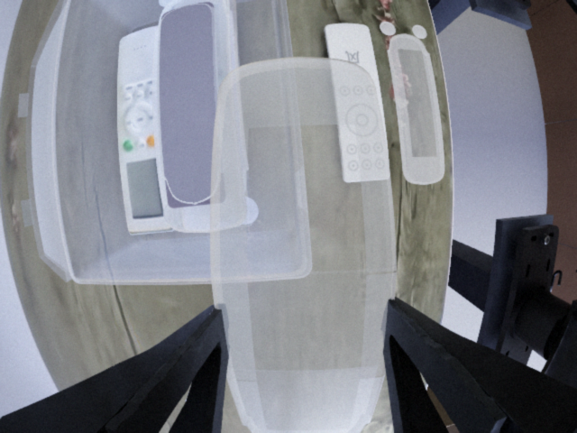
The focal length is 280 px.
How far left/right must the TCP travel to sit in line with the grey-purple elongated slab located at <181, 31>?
Left 8.7cm
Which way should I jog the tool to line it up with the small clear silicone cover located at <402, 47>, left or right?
Right
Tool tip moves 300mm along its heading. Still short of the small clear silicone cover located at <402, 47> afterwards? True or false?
False
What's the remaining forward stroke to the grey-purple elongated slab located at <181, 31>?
12.6cm
